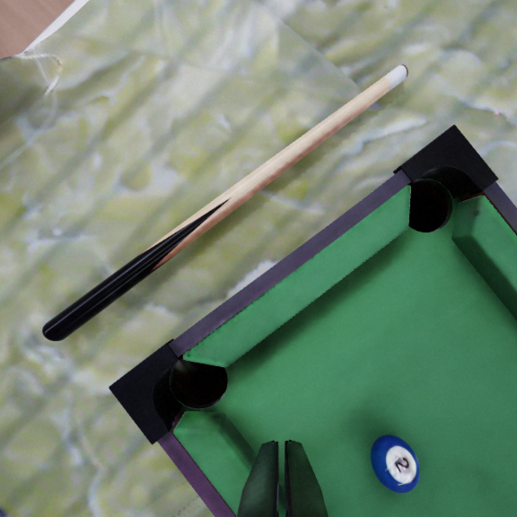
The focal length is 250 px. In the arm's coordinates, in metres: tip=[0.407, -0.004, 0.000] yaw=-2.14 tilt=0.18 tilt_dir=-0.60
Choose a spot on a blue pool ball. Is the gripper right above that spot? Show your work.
Blue pool ball: at (397, 460)
Where the gripper would land: (280, 410)
Offset right in the image ~ 0.059 m
Offset up in the image ~ -0.013 m
Image right, in the arm's axes = (cos(yaw), sin(yaw)) = (cos(-2.14), sin(-2.14)) = (-0.539, -0.842)
Image up, in the arm's axes = (-sin(yaw), cos(yaw)) = (0.842, -0.539)
Move = offset right * image right + offset up * image up = 0.059 * (-0.539, -0.842) + (-0.013) * (0.842, -0.539) = (-0.043, -0.043) m
New position = tip + move = (0.407, -0.004) + (-0.043, -0.043) = (0.364, -0.047) m
Length of the move = sqrt((-0.043)**2 + (-0.043)**2) = 0.061 m
Lined up (within 0.02 m)? 0.061 >= 0.02, so no
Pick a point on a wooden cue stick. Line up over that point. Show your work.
Wooden cue stick: at (337, 119)
Where the gripper would land: (280, 410)
Offset right in the image ~ 0.044 m
Offset up in the image ~ 0.203 m
Image right, in the arm's axes = (cos(yaw), sin(yaw)) = (cos(-2.14), sin(-2.14)) = (-0.539, -0.842)
Image up, in the arm's axes = (-sin(yaw), cos(yaw)) = (0.842, -0.539)
Move = offset right * image right + offset up * image up = 0.044 * (-0.539, -0.842) + 0.203 * (0.842, -0.539) = (0.147, -0.146) m
New position = tip + move = (0.407, -0.004) + (0.147, -0.146) = (0.554, -0.150) m
Length of the move = sqrt(0.147**2 + (-0.146)**2) = 0.207 m
Lined up already (within 0.02 m)? 0.207 >= 0.02, so no
